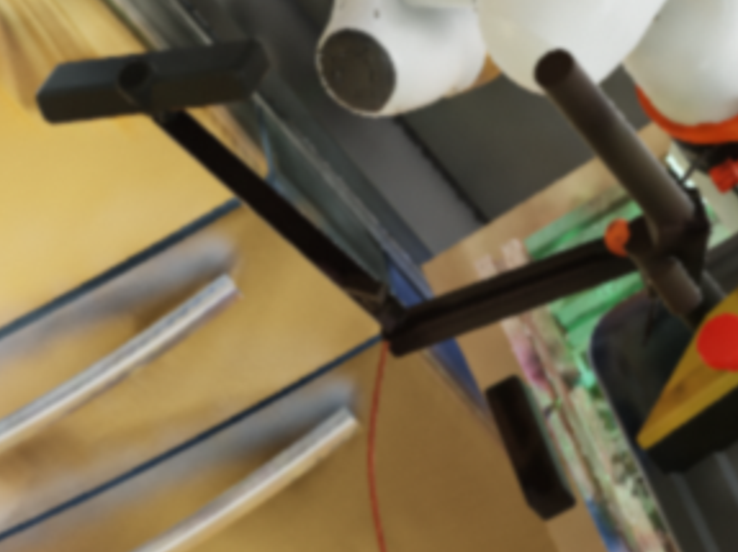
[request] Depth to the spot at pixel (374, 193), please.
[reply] ~4.66 m.
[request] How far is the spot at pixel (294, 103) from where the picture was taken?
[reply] ~4.55 m.
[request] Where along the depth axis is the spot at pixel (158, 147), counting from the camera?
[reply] ~4.40 m.
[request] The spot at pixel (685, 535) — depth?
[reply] ~3.88 m.
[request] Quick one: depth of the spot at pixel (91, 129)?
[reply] ~4.37 m.
